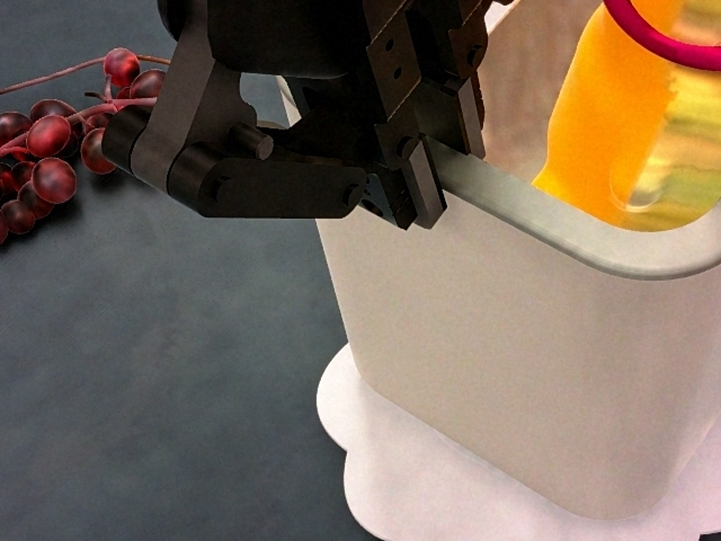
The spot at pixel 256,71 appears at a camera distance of 0.230 m.
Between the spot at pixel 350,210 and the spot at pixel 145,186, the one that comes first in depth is the spot at pixel 350,210.
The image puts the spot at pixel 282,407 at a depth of 0.484 m.
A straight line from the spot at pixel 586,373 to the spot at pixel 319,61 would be 0.140 m long.
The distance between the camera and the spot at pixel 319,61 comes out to 0.241 m.
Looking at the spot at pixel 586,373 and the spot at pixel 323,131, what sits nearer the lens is the spot at pixel 323,131.
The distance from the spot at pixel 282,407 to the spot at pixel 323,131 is 0.223 m.
